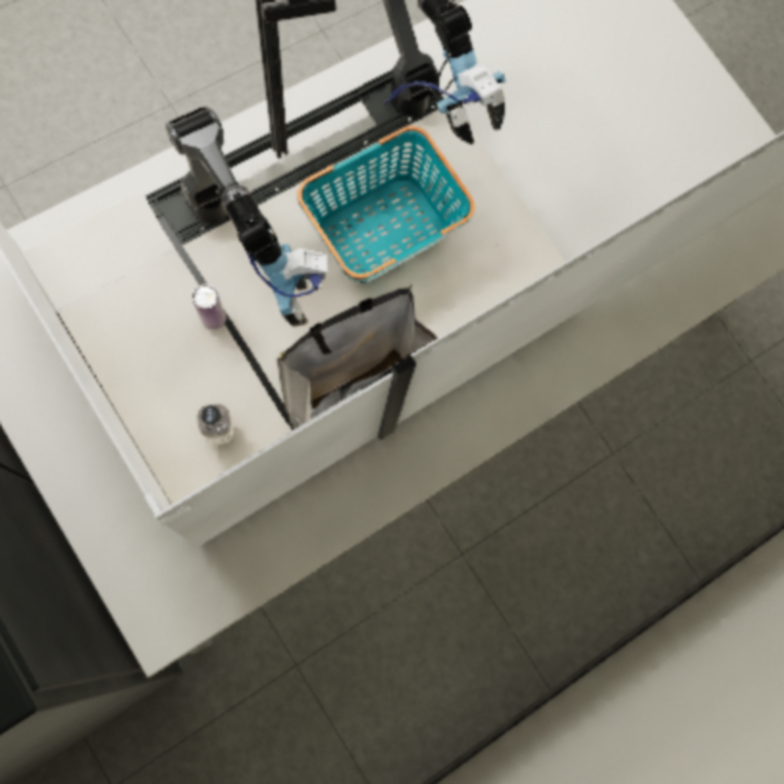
- true width of the teal basket: 1 ft.
